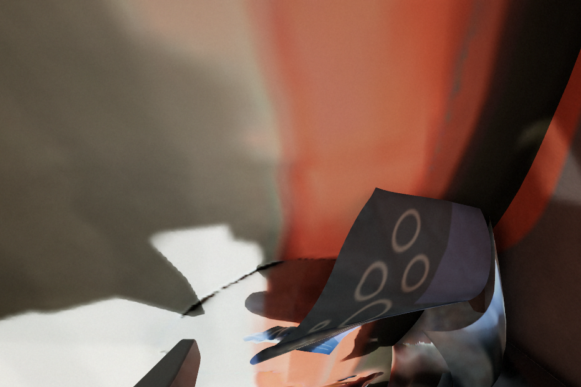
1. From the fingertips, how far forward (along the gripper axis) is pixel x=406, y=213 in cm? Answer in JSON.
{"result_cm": 0.8}
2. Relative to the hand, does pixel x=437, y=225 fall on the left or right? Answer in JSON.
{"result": "right"}
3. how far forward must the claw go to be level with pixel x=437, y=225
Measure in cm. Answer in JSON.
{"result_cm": 0.9}
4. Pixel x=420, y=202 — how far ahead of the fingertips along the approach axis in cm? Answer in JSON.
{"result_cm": 1.1}
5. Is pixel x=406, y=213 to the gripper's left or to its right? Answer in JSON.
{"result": "right"}
